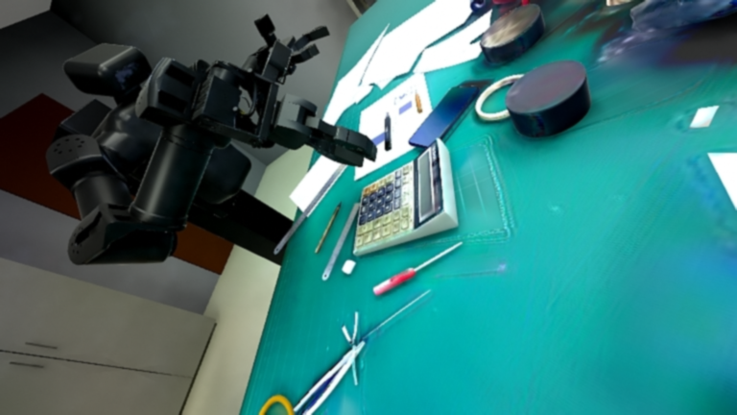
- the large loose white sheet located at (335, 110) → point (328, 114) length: 4.1 centimetres
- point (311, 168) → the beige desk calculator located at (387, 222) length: 46.4 centimetres
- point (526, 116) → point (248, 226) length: 100.8 centimetres
